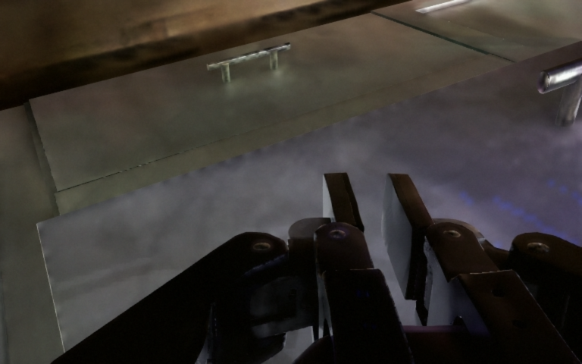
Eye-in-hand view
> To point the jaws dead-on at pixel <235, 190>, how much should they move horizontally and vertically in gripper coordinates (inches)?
Move 1.9 in to the left and 1.2 in down.
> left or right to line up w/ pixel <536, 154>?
Right, that's it.
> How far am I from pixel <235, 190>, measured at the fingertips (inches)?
3.9 in away.
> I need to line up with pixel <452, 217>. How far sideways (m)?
My estimate is 0.046 m to the right.
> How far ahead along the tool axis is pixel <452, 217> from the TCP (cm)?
4.5 cm in the pointing direction.
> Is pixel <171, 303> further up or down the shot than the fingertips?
In the shot, pixel <171, 303> appears further down.
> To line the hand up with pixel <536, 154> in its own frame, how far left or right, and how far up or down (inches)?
The in-plane displacement from the gripper axis to pixel <536, 154> amounts to 3.9 in to the right and 0.7 in down.
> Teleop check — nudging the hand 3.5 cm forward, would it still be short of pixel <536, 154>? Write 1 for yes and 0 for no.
1
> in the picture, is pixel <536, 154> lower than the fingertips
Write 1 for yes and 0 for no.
0.
